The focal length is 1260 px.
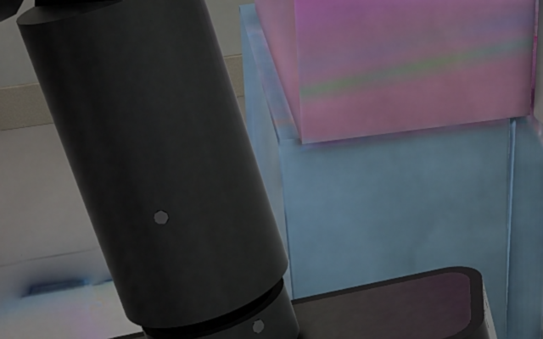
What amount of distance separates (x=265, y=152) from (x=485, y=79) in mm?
129

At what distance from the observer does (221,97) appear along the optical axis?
325mm

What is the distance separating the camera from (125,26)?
1.002 ft

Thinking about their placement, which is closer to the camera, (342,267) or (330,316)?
(330,316)

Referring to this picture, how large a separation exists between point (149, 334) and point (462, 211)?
26.2cm

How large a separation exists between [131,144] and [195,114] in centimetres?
1.8

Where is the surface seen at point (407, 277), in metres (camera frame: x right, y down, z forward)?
(0.040, 0.032, 0.368)

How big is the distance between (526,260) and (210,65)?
1.072 feet

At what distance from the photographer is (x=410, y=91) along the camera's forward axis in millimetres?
537

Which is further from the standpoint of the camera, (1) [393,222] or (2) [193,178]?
(1) [393,222]

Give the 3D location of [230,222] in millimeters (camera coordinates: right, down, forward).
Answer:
(-11, 14, 327)

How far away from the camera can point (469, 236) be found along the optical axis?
585mm

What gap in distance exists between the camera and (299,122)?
54.0 cm

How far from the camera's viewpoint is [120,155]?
316 millimetres

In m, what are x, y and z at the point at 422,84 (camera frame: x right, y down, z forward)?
(0.064, -0.036, 0.536)

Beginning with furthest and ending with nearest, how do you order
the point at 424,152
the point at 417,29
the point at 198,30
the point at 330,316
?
the point at 424,152 > the point at 417,29 > the point at 330,316 > the point at 198,30

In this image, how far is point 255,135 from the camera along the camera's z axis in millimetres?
671

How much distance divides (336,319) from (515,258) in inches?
10.63

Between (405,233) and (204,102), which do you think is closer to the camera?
(204,102)

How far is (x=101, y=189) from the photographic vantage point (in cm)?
32.3

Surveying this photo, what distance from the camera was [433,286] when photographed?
0.357 metres

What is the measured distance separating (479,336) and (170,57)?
0.354 feet

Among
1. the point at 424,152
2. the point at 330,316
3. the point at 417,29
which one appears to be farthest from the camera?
the point at 424,152
